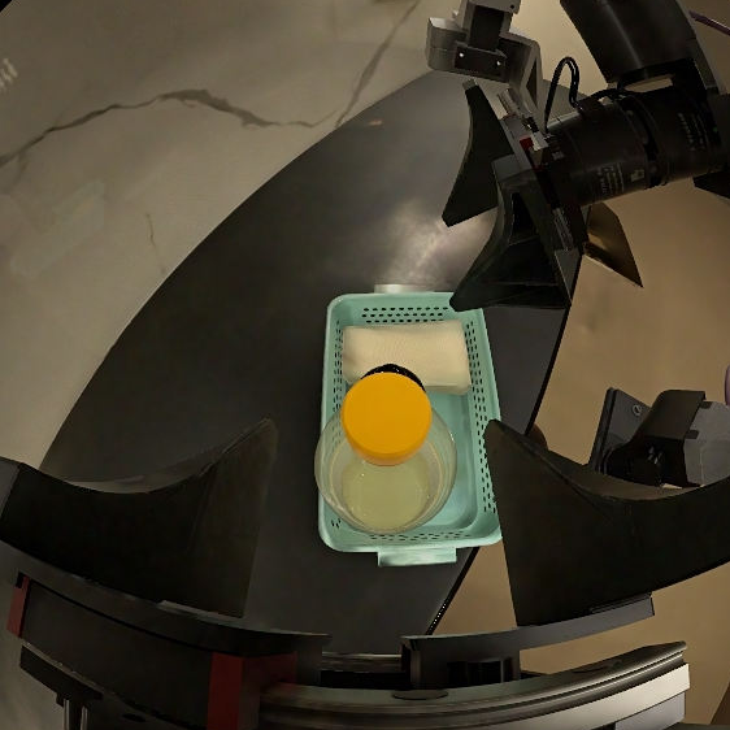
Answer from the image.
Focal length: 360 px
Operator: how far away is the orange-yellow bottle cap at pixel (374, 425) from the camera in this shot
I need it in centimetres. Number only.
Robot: 12.4
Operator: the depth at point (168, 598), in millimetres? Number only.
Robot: 63
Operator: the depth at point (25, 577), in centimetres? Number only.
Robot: 2.3
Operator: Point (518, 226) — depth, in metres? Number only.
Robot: 0.155
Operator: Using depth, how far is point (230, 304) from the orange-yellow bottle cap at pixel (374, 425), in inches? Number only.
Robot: 17.0
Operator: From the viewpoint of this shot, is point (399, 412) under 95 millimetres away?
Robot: No.
